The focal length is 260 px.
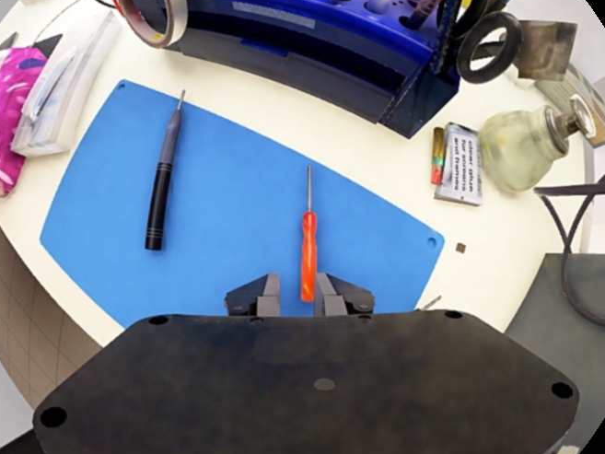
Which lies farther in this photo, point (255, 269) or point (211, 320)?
point (255, 269)

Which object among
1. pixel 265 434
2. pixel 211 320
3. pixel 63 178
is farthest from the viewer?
pixel 63 178

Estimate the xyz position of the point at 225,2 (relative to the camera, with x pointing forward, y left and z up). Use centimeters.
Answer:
(11.3, 4.7, 14.3)

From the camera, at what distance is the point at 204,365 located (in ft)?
0.114

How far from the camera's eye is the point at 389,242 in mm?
177

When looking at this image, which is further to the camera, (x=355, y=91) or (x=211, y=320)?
(x=355, y=91)

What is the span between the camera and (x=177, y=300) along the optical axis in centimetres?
16.6

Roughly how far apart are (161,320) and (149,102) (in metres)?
0.210

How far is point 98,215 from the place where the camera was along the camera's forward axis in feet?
0.551

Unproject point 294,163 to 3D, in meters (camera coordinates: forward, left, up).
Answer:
(0.179, 0.006, 0.045)

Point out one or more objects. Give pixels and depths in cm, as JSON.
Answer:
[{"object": "brownish-grey square plate", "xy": [532, 66], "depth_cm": 6.5}, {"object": "small orange-red screwdriver", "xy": [308, 273], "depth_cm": 16.3}, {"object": "glue package", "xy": [460, 145], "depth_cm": 18.1}, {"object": "black scissors", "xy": [474, 22], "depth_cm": 7.2}, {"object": "pink patterned packet", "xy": [5, 177], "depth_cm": 14.5}, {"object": "translucent parts box", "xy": [57, 119], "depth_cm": 14.5}]

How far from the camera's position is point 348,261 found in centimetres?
17.5

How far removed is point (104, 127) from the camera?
0.573 ft

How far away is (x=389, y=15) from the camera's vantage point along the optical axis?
0.101m

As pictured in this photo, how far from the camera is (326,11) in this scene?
0.337ft

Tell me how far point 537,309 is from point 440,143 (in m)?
0.178

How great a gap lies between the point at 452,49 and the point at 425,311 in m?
0.136

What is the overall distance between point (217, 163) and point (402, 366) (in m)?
0.176
